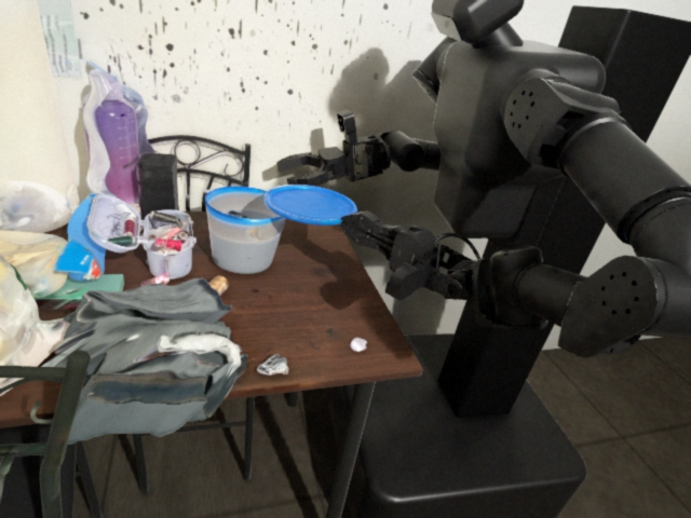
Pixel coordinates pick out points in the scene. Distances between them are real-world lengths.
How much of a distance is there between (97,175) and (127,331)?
494 mm

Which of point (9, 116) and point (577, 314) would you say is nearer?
point (577, 314)

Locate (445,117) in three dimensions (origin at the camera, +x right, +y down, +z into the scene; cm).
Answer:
(20.1, -28.5, 87.0)

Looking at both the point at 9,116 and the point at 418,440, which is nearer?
the point at 9,116

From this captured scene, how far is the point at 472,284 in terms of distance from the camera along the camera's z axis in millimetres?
719

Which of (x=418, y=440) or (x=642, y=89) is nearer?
(x=642, y=89)

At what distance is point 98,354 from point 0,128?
1.759ft

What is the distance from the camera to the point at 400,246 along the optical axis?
2.477 ft

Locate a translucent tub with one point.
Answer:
(224, 230)

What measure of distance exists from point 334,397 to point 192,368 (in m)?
0.84

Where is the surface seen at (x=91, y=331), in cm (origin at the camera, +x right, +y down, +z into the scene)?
(-36.5, 10.4, 62.1)

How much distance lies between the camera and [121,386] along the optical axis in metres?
0.57

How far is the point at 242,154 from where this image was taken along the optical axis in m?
1.16

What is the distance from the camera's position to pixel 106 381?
22.39 inches

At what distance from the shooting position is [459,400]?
121.1 centimetres

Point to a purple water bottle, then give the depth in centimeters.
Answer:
[114,162], 97.3 centimeters

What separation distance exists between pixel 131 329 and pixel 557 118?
0.65m

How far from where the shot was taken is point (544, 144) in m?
0.58

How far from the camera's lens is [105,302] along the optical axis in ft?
2.17
